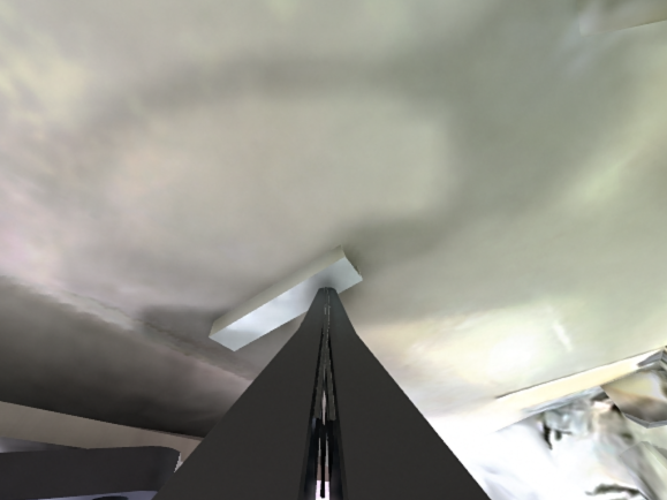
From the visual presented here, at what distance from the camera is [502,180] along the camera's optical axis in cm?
9.2

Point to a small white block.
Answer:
(278, 310)

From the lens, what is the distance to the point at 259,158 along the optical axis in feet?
0.233

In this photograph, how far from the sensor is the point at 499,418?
0.916 ft

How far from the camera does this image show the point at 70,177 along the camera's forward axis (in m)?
0.064

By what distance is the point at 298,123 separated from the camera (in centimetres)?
6.7

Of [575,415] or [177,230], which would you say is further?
[575,415]

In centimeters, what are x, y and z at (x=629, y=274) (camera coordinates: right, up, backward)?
(18.2, -1.5, -14.6)

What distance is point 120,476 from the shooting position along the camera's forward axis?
6.4 centimetres

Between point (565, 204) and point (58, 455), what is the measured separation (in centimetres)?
20.5

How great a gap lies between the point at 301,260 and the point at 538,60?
4.08 inches

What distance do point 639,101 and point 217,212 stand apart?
0.157 m

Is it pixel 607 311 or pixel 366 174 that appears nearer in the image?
pixel 366 174

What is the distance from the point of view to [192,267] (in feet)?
0.295

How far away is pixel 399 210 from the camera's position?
0.091m

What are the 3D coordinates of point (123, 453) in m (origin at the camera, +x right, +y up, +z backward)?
(-0.066, -0.063, -0.068)

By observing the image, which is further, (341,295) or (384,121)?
(341,295)

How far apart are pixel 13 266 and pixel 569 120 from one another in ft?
0.688
